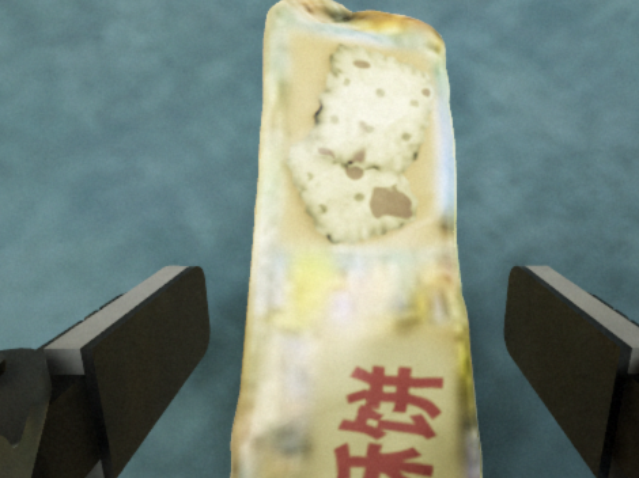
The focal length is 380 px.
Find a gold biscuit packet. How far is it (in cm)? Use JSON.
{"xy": [350, 326], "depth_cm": 7.3}
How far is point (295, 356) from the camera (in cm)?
7.2
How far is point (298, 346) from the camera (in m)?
0.072
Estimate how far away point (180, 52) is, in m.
0.162
